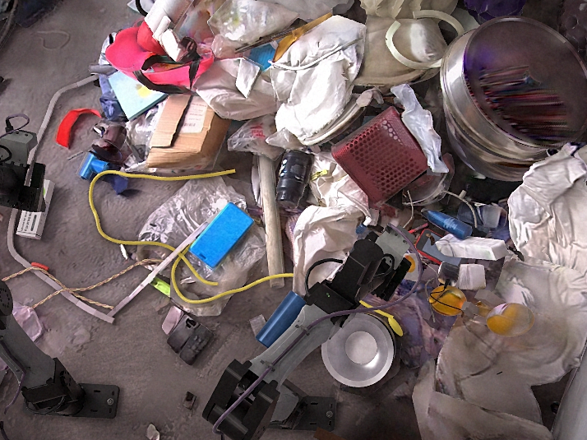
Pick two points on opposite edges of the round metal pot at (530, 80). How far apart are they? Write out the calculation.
Real size ≈ 30.0 cm
Endpoints: (453, 118), (581, 56)
Size in the image = √((581 − 453)² + (118 − 56)²) = 142 px
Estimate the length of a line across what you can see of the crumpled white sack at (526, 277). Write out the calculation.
Real size ≈ 58.2 cm
Endpoints: (473, 439), (572, 142)
Size in the image = √((572 − 473)² + (439 − 142)²) = 313 px
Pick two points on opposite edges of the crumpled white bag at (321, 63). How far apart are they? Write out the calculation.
Real size ≈ 30.3 cm
Endpoints: (294, 149), (337, 14)
Size in the image = √((337 − 294)² + (149 − 14)²) = 142 px
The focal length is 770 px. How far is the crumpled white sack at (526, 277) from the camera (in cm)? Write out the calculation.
Depth = focal length × real size / size in the image = 770 × 58.2 / 313 = 143.2 cm
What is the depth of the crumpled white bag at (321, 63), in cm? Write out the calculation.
Depth = focal length × real size / size in the image = 770 × 30.3 / 142 = 164.3 cm
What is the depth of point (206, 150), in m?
1.66
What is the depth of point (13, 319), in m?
1.40
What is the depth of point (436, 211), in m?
1.64
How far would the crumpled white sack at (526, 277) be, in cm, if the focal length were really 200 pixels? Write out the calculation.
Depth = focal length × real size / size in the image = 200 × 58.2 / 313 = 37.2 cm
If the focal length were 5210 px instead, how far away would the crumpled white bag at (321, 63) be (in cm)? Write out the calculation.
Depth = focal length × real size / size in the image = 5210 × 30.3 / 142 = 1111.7 cm
